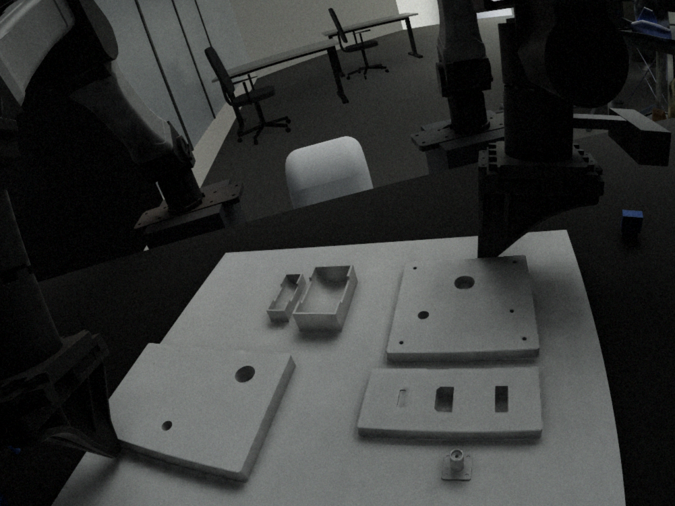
Looking at point <486, 498> and point <318, 459>, the one further back is point <318, 459>.
In the real scene, point <272, 372> and point <643, 479> are separated by 0.264 m, point to point.
Point <272, 372> is at a depth of 0.308 m.
